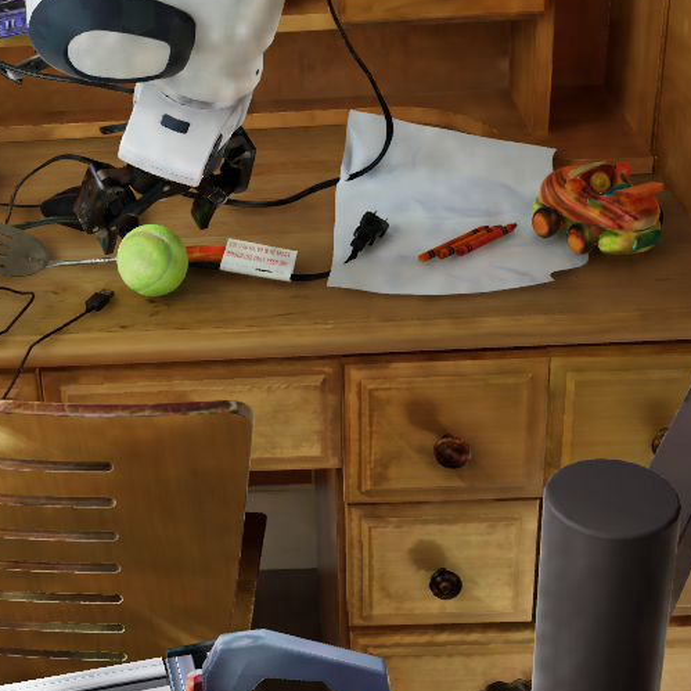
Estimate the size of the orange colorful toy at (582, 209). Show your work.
Physical span ≈ 11.8 cm
Endpoints: (533, 209), (661, 209)
Span in pixels = 661 - 533 = 128 px
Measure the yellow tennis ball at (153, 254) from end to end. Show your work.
Physical span ≈ 6.2 cm
Endpoints: (153, 224), (153, 295)
Span in pixels = 295 - 224 = 71 px
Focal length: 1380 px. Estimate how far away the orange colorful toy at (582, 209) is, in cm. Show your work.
Depth = focal length · physical span / span in pixels = 1380 · 11.8 / 128 = 127.2 cm
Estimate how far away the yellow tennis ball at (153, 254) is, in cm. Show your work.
Depth = focal length · physical span / span in pixels = 1380 · 6.2 / 71 = 120.5 cm
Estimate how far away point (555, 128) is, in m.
1.465
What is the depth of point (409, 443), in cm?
119.2
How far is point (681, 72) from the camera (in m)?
1.296
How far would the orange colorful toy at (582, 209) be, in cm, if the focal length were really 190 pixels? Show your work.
Depth = focal length · physical span / span in pixels = 190 · 11.8 / 128 = 17.5 cm
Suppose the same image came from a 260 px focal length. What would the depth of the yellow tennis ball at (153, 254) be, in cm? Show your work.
Depth = focal length · physical span / span in pixels = 260 · 6.2 / 71 = 22.7 cm
